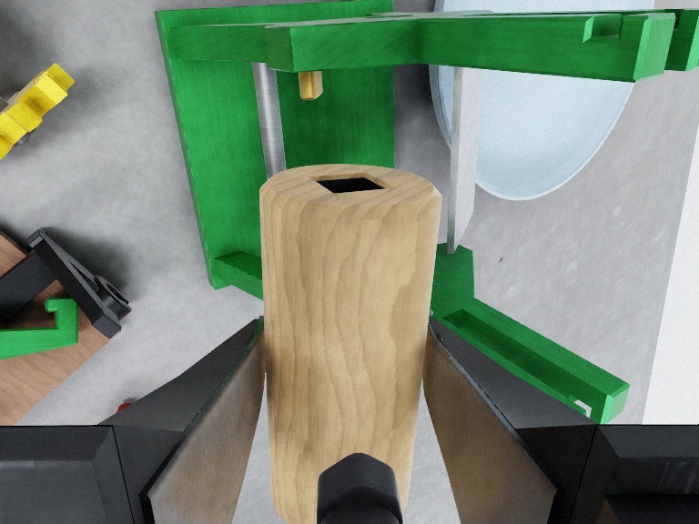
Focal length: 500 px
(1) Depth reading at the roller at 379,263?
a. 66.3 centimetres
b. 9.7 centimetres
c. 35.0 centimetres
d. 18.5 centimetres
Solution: b
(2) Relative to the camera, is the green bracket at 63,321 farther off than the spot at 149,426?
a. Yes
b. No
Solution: a
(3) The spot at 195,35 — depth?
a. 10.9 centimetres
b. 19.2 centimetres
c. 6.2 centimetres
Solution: b
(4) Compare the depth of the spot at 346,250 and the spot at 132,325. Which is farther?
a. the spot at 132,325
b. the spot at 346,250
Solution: a
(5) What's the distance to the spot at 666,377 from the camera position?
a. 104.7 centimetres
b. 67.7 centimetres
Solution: b
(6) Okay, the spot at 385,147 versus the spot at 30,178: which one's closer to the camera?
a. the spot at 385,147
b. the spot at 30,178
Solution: b
